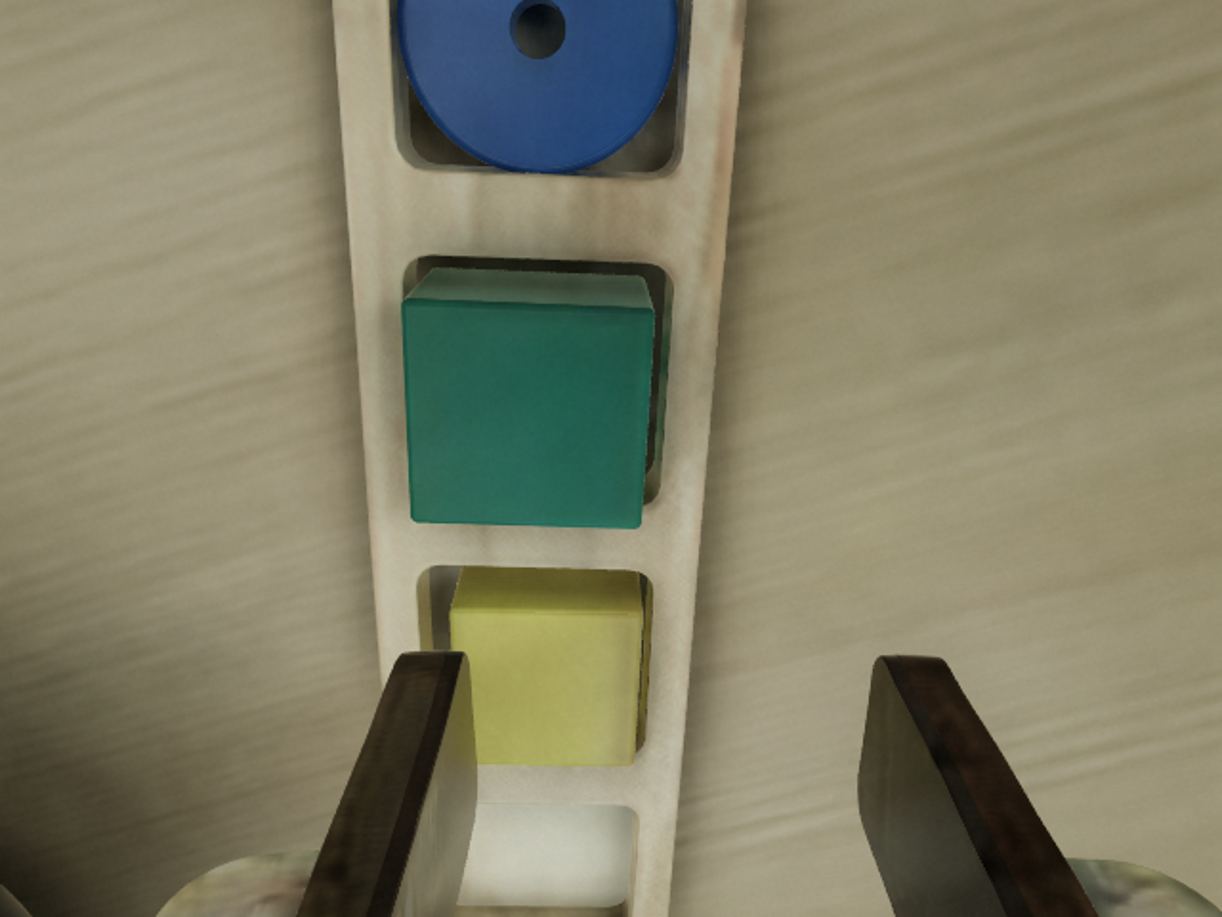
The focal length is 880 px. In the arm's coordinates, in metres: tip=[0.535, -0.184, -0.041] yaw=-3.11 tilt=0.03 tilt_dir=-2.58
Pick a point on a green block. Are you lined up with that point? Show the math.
Green block: pixel (495, 449)
Where the gripper would land: (643, 527)
Gap right in the image ~ -0.021 m
Gap up in the image ~ 0.020 m
Image right, in the arm's axes = (cos(yaw), sin(yaw)) = (cos(-3.11), sin(-3.11)) = (-1.000, -0.032)
Image up, in the arm's axes = (-sin(yaw), cos(yaw)) = (0.032, -1.000)
Move = gap right * image right + gap up * image up = -0.021 * (-1.000, -0.032) + 0.020 * (0.032, -1.000) = (0.022, -0.019) m
New position = tip + move = (0.535, -0.184) + (0.022, -0.019) = (0.557, -0.203) m
Distance to move = sqrt(0.022**2 + (-0.019)**2) = 0.029 m
Lined up (within 0.02 m)? 0.029 >= 0.02, so no
